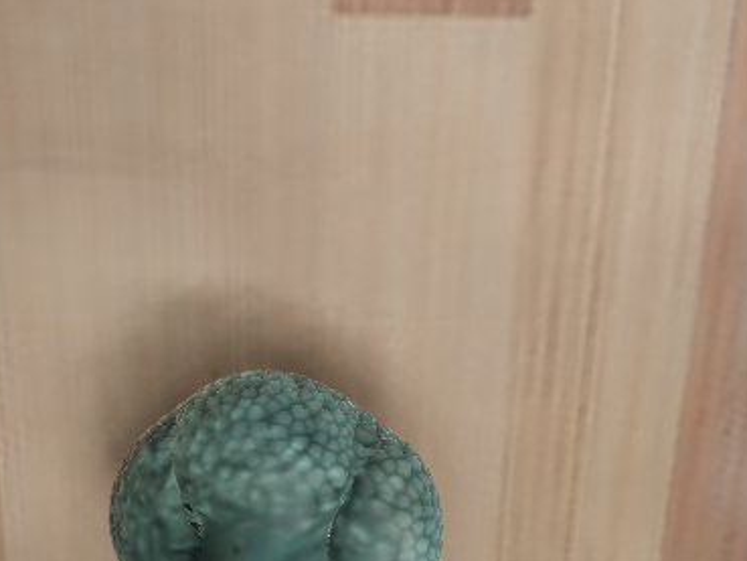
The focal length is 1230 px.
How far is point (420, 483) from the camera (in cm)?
18.8
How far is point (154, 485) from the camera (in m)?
0.190
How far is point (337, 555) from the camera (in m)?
0.184
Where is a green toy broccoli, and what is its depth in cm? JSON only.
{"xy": [276, 468], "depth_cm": 18.2}
